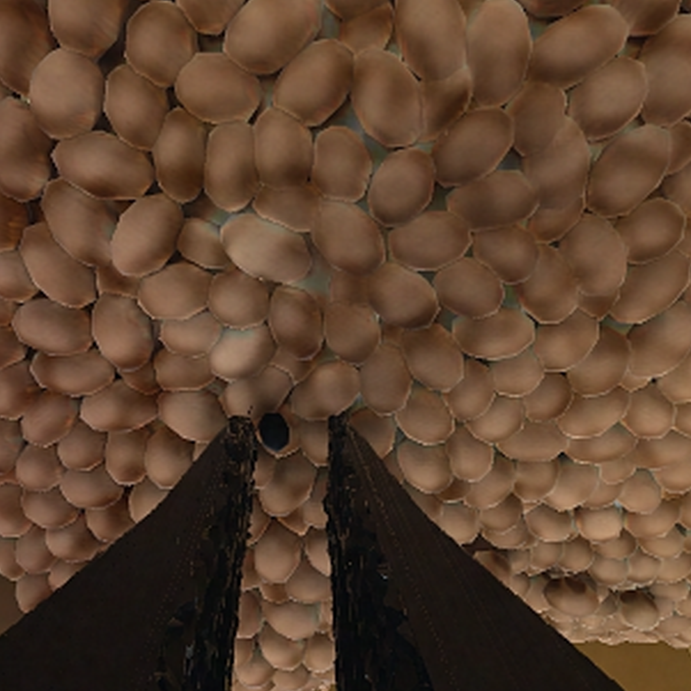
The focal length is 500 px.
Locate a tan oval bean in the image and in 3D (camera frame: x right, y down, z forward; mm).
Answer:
(579, 602), at (67, 74, 161)

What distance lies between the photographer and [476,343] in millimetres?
103

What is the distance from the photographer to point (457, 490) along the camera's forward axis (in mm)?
125

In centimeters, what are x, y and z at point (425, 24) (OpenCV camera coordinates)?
(1.3, -5.2, 7.9)

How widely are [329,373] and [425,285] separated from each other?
0.085 ft

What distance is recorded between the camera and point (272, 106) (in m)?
0.083

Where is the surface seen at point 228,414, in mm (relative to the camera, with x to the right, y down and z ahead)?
(-25, 14, 105)

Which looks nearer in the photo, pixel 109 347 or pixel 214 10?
pixel 214 10

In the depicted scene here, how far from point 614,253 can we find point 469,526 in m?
0.072

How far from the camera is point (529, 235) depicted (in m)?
0.097

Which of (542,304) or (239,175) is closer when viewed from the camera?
(239,175)

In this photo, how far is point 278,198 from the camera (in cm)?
8.5

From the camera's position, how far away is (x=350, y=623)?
0.079 metres

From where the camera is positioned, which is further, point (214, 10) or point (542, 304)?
point (542, 304)

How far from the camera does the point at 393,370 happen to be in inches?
4.02

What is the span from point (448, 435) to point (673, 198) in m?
0.063

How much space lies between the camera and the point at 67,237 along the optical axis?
0.270 ft

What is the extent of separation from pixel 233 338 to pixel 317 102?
0.045 metres
